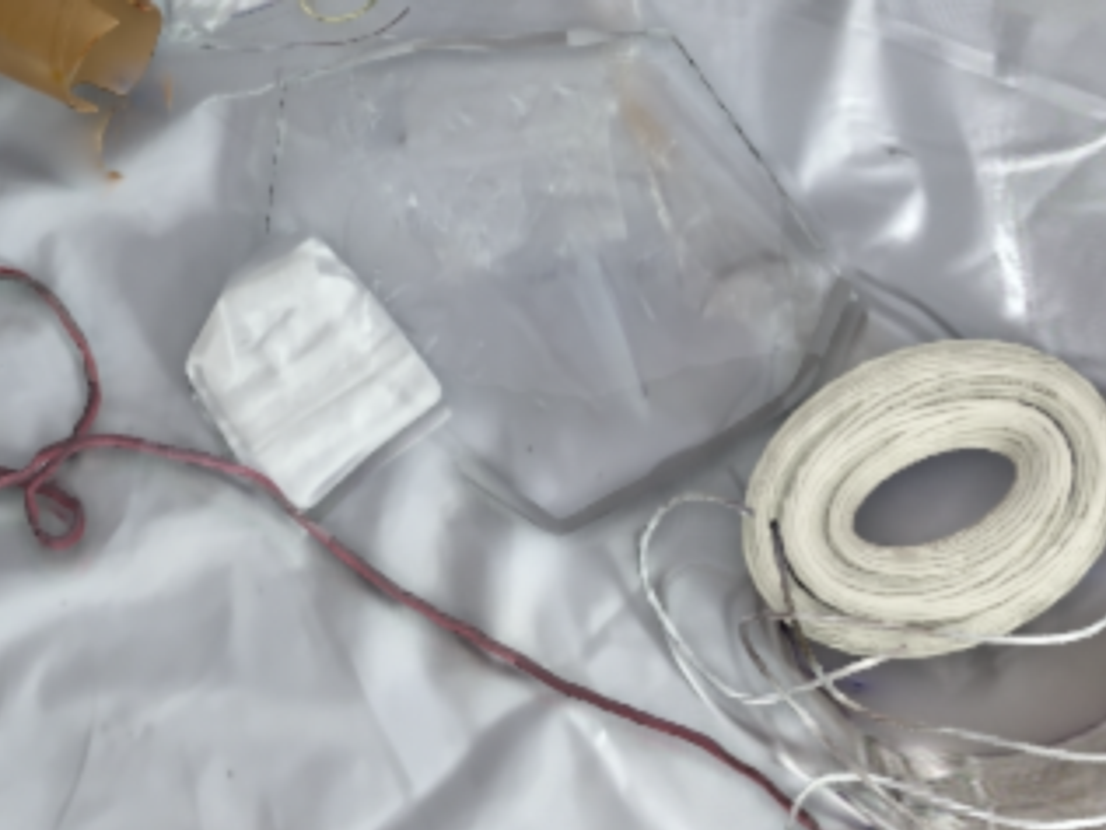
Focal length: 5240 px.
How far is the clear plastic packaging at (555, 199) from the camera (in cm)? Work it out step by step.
Physical size ≈ 29.2 cm
Edges: (227, 199), (779, 199)
Size in pixels = 779 - 227 = 552 px
Depth = focal length × physical size / size in pixels = 5240 × 29.2 / 552 = 277.2 cm
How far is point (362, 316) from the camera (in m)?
2.725
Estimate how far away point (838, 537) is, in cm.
262.1
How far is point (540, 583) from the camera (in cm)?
266.6
